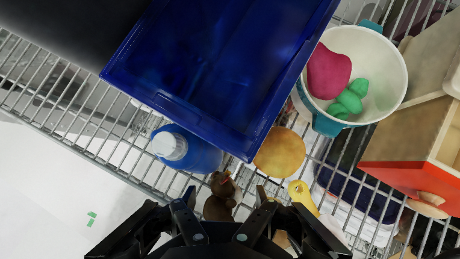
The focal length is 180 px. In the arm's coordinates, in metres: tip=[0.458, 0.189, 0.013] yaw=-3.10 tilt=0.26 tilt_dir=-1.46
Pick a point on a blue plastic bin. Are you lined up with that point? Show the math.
Blue plastic bin: at (254, 49)
Where the gripper would land: (226, 190)
Error right in the image ≈ 0.042 m
Error up in the image ≈ 0.207 m
Image right, in the arm's axes = (cos(yaw), sin(yaw)) = (cos(-3.10), sin(-3.10)) = (-0.999, -0.042)
Image up, in the arm's axes = (-sin(yaw), cos(yaw)) = (0.042, -0.999)
Move = error right × image right + error up × image up = 0.042 × (-0.999, -0.042) + 0.207 × (0.042, -0.999) = (-0.033, -0.209) m
Goal = tip + move = (0.458, 0.189) + (-0.033, -0.209) = (0.425, -0.020) m
Length of the move = √((-0.033)² + (-0.209)²) = 0.212 m
Lined up (within 0.02 m)? 0.212 ≥ 0.02, so no
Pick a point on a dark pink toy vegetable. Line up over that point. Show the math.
Dark pink toy vegetable: at (325, 82)
Where the gripper would land: (226, 190)
Error right in the image ≈ 0.121 m
Error up in the image ≈ 0.130 m
Image right, in the arm's axes = (cos(yaw), sin(yaw)) = (cos(-3.10), sin(-3.10)) = (-0.999, -0.042)
Image up, in the arm's axes = (-sin(yaw), cos(yaw)) = (0.042, -0.999)
Move = error right × image right + error up × image up = 0.121 × (-0.999, -0.042) + 0.130 × (0.042, -0.999) = (-0.115, -0.135) m
Goal = tip + move = (0.458, 0.189) + (-0.115, -0.135) = (0.343, 0.054) m
Length of the move = √((-0.115)² + (-0.135)²) = 0.177 m
Lined up already (within 0.02 m)? 0.177 ≥ 0.02, so no
